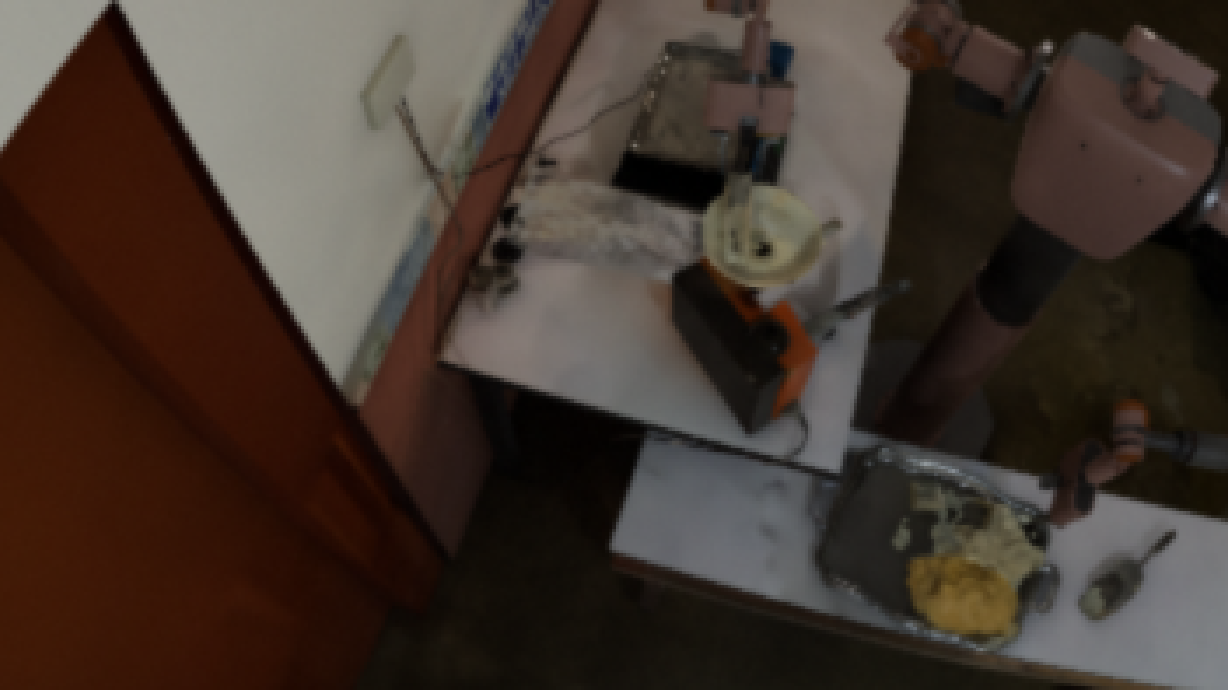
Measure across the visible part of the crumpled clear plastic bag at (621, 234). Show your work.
Physical size ≈ 36.4 cm
Endpoints: (521, 206), (692, 254)
Size in the image = √((692 − 521)² + (254 − 206)²) = 178 px
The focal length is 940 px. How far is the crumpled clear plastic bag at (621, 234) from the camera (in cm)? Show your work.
Depth = focal length × physical size ÷ size in the image = 940 × 36.4 ÷ 178 = 192.2 cm
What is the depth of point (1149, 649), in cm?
157.9
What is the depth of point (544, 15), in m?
1.93
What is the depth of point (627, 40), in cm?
223.2
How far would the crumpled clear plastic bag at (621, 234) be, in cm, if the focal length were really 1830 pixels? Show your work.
Depth = focal length × physical size ÷ size in the image = 1830 × 36.4 ÷ 178 = 374.2 cm
